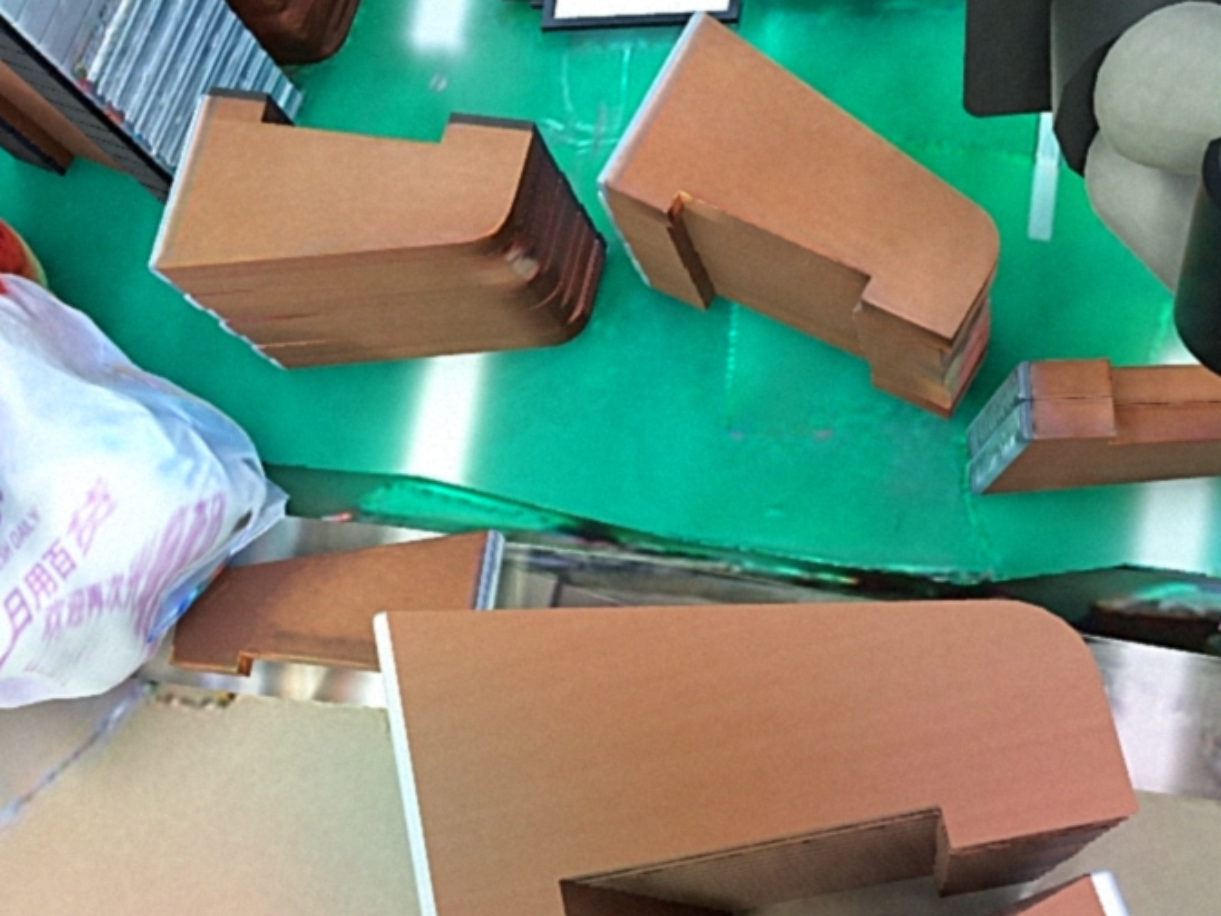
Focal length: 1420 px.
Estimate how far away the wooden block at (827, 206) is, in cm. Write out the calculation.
True size ≈ 15.6 cm
Opposite edges: (644, 98), (983, 298)
Apparent size = √((983 − 644)² + (298 − 98)²) = 394 px
Depth = focal length × true size / apparent size = 1420 × 15.6 / 394 = 56.2 cm
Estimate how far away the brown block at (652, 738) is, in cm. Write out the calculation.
True size ≈ 15.4 cm
Opposite edges: (399, 781), (1097, 665)
Apparent size = √((1097 − 399)² + (781 − 665)²) = 708 px
Depth = focal length × true size / apparent size = 1420 × 15.4 / 708 = 30.9 cm
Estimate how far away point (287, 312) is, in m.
0.645
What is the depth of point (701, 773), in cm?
31.1
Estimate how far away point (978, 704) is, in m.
0.296
